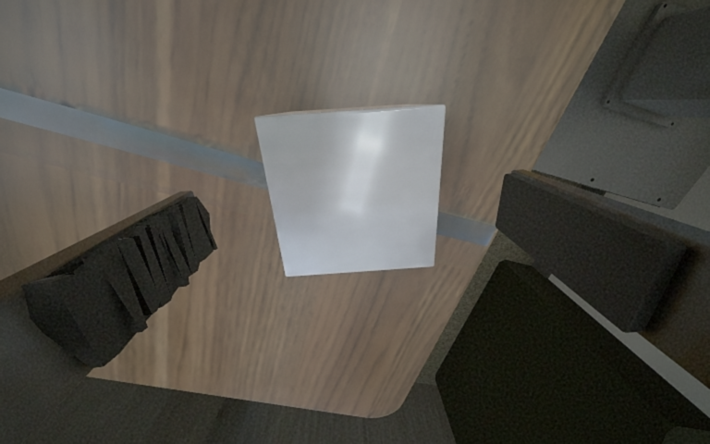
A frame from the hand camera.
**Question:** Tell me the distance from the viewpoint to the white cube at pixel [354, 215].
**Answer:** around 4.1 in

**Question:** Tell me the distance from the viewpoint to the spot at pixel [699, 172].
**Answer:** around 25.5 in

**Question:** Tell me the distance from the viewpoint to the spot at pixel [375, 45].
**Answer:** around 5.4 in

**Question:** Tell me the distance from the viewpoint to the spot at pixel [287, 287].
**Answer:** around 7.8 in

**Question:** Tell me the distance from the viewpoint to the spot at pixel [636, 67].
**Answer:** around 20.9 in

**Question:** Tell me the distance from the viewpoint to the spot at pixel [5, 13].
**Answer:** around 5.0 in

